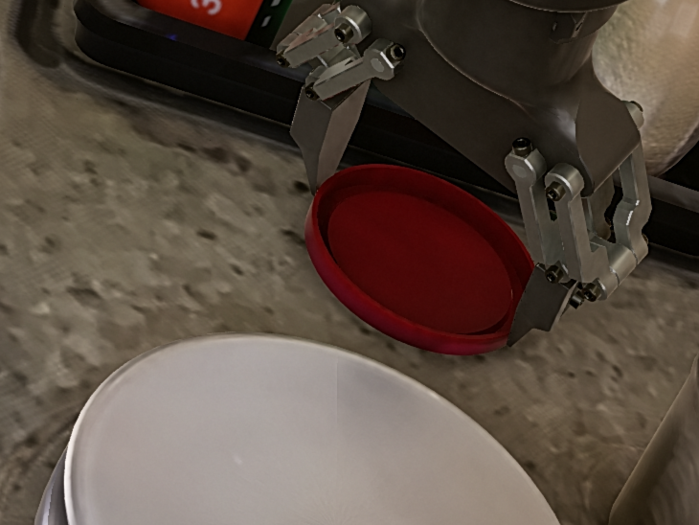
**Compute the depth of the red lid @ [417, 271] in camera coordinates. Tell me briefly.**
29.6 inches.

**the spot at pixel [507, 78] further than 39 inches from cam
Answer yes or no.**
No

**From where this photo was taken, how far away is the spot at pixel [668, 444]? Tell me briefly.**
Close to 26.2 inches.

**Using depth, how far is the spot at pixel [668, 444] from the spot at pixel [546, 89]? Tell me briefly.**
Looks like 4.4 inches.

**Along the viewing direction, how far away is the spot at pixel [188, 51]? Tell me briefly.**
About 29.7 inches from the camera.

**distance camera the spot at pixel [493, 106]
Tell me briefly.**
Close to 25.7 inches.

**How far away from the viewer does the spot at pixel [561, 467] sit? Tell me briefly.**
28.1 inches, roughly.

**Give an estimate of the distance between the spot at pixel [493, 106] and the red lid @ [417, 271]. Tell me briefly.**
Around 4.4 inches, point to point.

